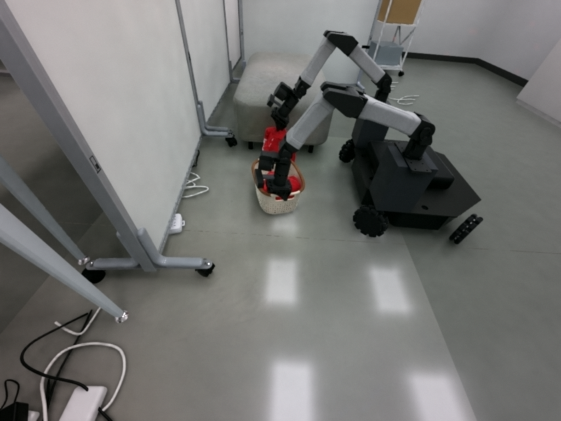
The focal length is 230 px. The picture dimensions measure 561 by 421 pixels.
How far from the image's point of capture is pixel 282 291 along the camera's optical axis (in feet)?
2.811

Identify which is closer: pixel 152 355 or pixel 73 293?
pixel 152 355

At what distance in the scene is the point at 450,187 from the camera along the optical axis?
1.097 meters

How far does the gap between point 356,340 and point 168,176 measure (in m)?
0.929

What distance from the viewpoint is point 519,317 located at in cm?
84.2

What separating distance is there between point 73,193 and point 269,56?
155.3 centimetres

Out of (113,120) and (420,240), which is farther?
(420,240)

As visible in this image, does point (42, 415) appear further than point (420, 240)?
No

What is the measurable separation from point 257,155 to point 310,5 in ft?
4.863

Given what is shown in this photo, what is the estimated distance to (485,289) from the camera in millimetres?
913

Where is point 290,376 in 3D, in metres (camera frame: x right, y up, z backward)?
(0.030, -0.484, -0.676)

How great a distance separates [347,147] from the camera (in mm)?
1388

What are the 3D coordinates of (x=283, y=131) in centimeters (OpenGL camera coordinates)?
(1.6, 42.8, -125.2)

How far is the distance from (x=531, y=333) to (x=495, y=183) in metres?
0.972

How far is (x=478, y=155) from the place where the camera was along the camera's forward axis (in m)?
1.668

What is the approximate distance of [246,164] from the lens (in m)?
1.415

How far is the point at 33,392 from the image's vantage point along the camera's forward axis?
24.28 inches
